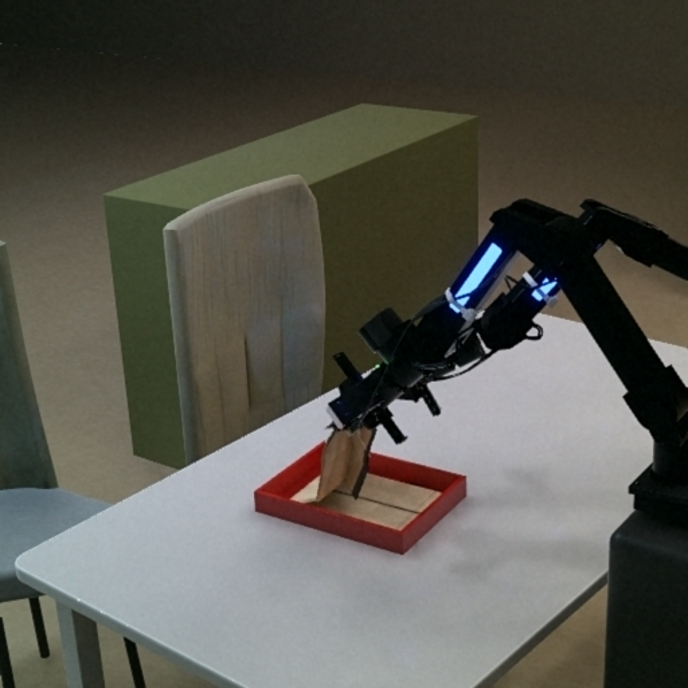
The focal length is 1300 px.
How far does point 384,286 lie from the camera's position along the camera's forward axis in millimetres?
4149

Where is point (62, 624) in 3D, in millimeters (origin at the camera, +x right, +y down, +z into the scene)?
(-460, 458, 2127)

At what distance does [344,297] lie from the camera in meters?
3.972

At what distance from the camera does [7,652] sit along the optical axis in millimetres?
2563

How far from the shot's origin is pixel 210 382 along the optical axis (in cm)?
286.6

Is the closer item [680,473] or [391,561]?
[680,473]

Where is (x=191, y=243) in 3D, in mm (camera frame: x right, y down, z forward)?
(-319, -209, 2720)

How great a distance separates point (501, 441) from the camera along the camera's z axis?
240.0 cm

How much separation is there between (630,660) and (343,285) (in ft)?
7.428

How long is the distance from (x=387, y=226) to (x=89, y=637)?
7.240ft

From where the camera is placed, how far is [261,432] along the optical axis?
2480mm

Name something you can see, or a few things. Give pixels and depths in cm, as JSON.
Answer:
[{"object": "box", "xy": [272, 493], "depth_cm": 221.9}]

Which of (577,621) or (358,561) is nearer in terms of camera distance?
(358,561)

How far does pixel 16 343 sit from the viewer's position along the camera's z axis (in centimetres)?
278.2

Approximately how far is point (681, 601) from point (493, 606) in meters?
0.295

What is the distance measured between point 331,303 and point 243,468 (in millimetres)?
1616

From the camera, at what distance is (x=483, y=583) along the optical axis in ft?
6.456

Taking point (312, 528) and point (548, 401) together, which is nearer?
point (312, 528)
